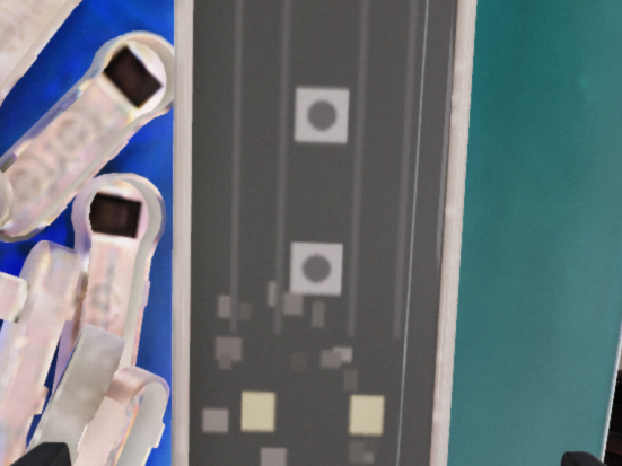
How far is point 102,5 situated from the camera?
22.1cm

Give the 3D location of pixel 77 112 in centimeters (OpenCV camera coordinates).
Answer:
(-4.9, -2.5, 21.6)

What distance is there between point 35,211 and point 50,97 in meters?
0.02

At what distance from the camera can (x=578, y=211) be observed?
296mm

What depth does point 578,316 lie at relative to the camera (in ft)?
0.97

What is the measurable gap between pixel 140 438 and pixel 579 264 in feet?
0.47

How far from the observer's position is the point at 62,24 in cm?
21.6

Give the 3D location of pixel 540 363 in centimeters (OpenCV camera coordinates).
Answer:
(6.5, 3.7, 28.9)

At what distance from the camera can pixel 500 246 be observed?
282 millimetres

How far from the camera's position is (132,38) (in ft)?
0.72

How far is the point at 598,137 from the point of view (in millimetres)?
300

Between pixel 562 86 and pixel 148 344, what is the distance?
0.476 feet

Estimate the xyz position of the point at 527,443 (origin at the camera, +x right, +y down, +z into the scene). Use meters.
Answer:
(0.062, 0.060, 0.287)

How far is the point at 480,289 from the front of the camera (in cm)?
27.8

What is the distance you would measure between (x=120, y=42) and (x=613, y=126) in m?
0.16

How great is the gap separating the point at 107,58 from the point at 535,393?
0.15 m

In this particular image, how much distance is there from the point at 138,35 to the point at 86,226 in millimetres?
42

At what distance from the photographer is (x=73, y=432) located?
0.636 ft
